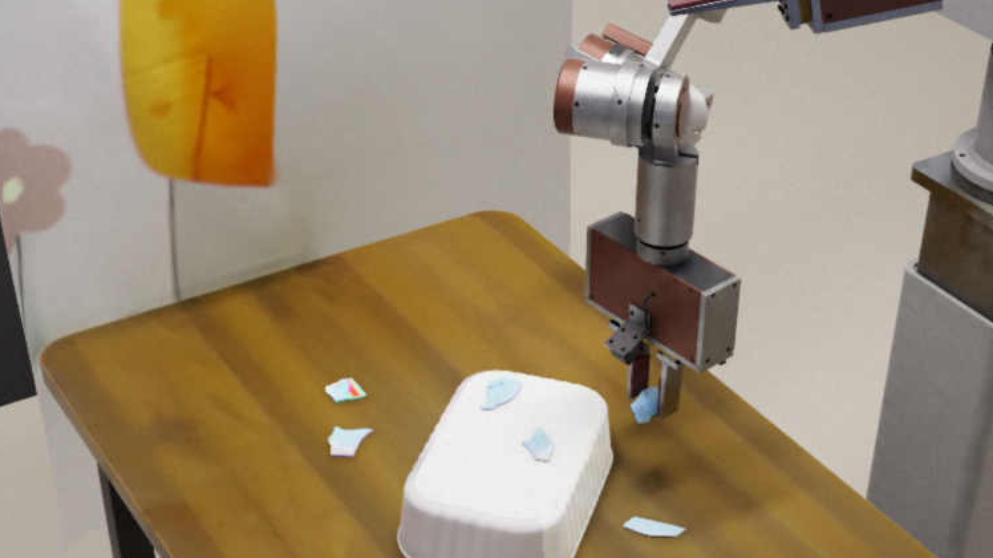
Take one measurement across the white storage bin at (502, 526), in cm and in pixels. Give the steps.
Physical size ≈ 16.8 cm
Opposite edges: (424, 446), (592, 513)
Size in the image = √((592 - 424)² + (513 - 446)²) = 181 px
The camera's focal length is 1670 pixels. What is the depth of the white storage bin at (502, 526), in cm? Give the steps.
Depth = focal length × physical size / size in the image = 1670 × 16.8 / 181 = 155.0 cm
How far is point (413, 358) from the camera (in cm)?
178.0
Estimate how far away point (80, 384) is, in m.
1.738
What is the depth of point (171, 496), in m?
1.589
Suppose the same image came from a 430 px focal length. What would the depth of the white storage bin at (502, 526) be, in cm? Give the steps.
Depth = focal length × physical size / size in the image = 430 × 16.8 / 181 = 39.9 cm
